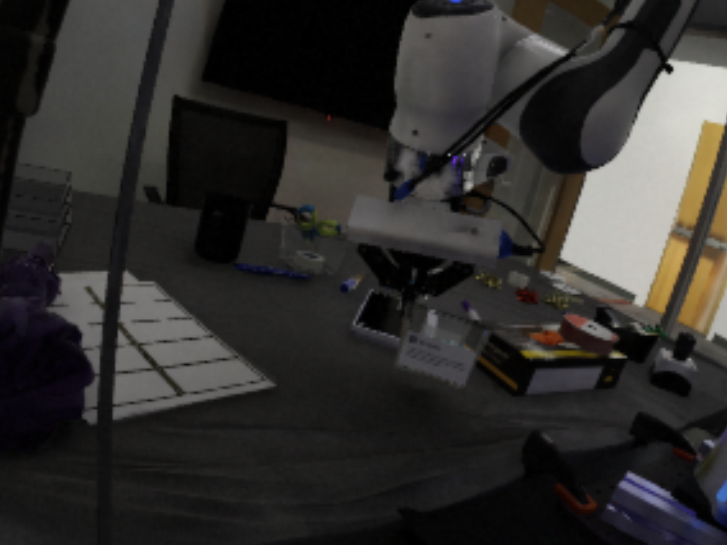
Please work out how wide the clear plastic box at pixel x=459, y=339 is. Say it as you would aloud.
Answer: nine centimetres
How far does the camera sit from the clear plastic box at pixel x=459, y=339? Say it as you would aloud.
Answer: sixty centimetres
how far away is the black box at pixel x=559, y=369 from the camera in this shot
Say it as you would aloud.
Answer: seventy-five centimetres
